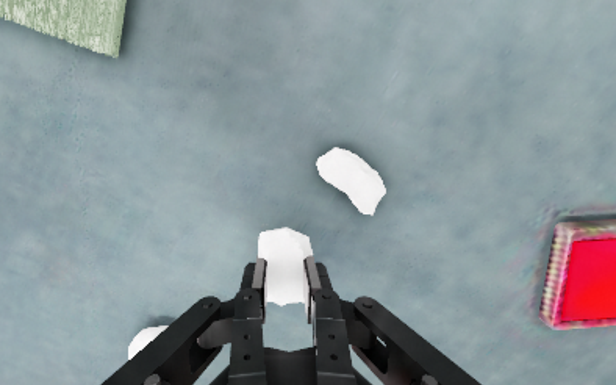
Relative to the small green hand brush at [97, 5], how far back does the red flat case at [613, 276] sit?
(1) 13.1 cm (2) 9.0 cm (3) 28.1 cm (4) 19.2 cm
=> 2
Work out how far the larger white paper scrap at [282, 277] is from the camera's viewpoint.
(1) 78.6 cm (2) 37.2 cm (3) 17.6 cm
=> 3
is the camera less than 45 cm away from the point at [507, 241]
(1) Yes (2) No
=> 1
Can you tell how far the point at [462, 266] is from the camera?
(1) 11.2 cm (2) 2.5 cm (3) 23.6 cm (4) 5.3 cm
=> 3
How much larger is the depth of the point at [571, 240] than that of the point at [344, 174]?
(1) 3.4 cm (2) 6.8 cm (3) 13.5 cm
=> 1
